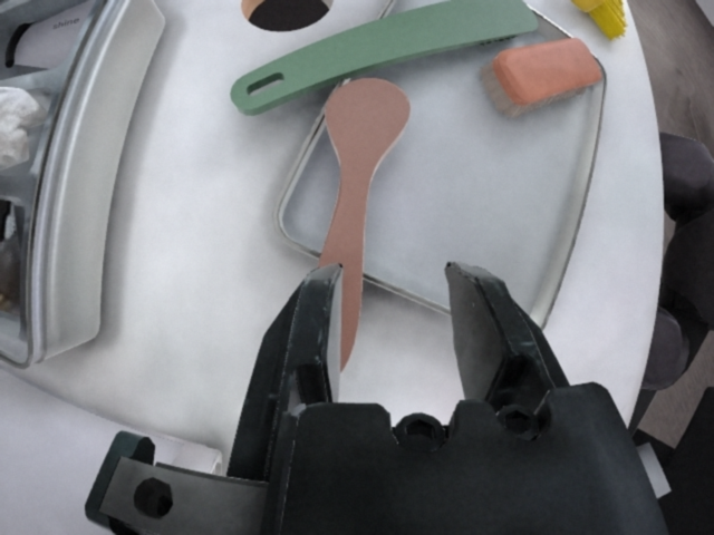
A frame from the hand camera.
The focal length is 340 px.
Q1. Is the spot at pixel (x=687, y=153) set back farther from the camera than the green handled brush located at (x=455, y=29)?
(A) No
(B) Yes
A1. B

Q2. camera to the reddish-brown brush located at (x=374, y=129) longer than camera to the spot at pixel (x=565, y=247)?
(A) No
(B) Yes
A2. A

Q3. Can you tell if the spot at pixel (x=393, y=51) is more than 0.06 meters away from the camera?
(A) Yes
(B) No
A3. A

Q4. Please report the distance between the lens and the spot at pixel (x=249, y=492).
(A) 0.12 meters
(B) 0.03 meters
(C) 0.06 meters
A4. B

